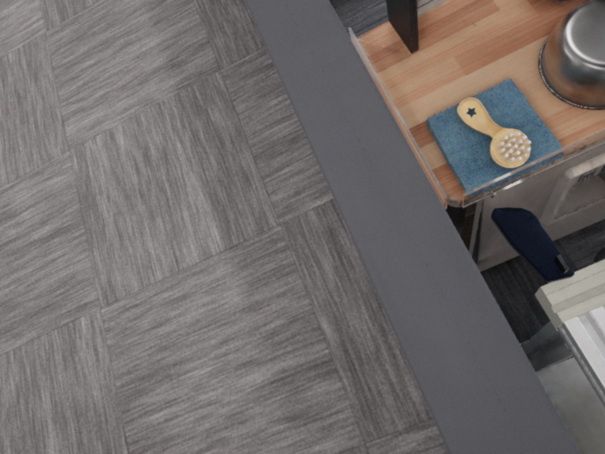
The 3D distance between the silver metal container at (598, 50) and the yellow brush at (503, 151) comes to 13 centimeters.
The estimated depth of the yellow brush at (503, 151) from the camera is 53 centimeters.
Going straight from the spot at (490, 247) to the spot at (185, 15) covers 112 centimeters.
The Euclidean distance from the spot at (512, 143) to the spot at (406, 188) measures 26 centimeters.
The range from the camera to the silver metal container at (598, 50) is 53 centimeters.
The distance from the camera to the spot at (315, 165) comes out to 122 centimeters.
